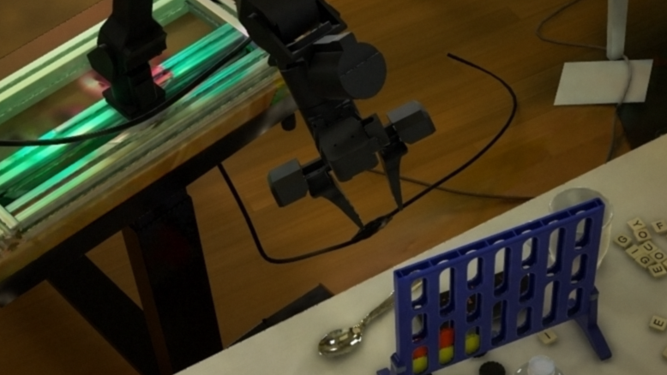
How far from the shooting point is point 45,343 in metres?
2.543

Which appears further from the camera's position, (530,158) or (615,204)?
(530,158)

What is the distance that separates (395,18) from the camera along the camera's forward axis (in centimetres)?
313.5

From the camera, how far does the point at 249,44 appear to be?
189.7cm

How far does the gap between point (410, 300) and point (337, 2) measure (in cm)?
175.8

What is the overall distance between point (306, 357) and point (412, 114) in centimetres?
42.7

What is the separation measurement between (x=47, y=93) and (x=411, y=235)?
0.963 m

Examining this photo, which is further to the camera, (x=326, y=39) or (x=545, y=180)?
(x=545, y=180)

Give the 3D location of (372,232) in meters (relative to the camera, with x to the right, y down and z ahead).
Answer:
(0.070, 0.081, 2.436)

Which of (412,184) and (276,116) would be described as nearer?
(276,116)

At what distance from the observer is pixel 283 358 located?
1726mm

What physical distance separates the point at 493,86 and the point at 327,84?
164.3 cm

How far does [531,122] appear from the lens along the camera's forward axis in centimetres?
287.7

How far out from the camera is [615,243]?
5.986ft

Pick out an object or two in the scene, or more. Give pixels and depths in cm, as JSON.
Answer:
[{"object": "silver spoon", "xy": [329, 348], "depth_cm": 171.9}, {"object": "blue game board", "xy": [534, 304], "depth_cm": 162.5}, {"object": "paper", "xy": [595, 89], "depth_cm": 292.8}]

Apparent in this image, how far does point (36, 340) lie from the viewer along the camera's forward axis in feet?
8.366

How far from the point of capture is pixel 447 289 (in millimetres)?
1788

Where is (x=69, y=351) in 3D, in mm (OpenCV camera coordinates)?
(-495, 307, 2528)
